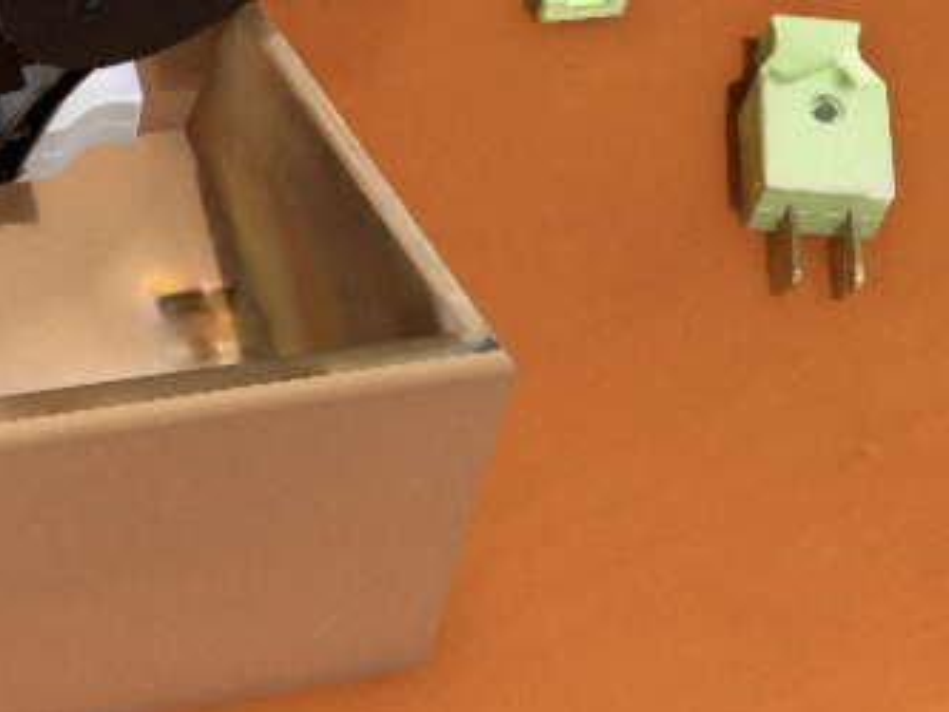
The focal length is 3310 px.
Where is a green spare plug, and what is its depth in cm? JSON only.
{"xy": [822, 158], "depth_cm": 66.6}
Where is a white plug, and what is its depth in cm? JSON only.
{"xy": [32, 166], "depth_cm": 56.7}
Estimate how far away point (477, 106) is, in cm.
68.3
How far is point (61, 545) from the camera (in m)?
0.536
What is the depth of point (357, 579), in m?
0.576
